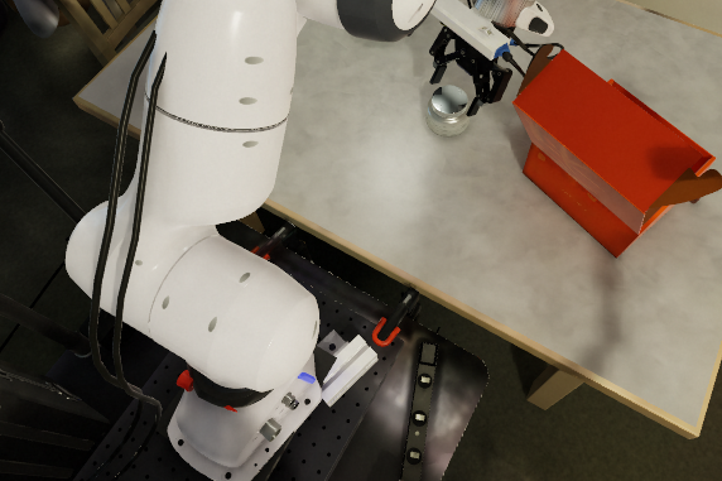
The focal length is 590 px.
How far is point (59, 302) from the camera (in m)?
1.72
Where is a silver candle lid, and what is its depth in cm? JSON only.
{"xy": [456, 101], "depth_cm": 102.6}
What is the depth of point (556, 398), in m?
1.39
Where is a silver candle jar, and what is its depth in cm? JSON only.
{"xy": [457, 124], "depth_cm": 103.3}
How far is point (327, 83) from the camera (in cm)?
113.5
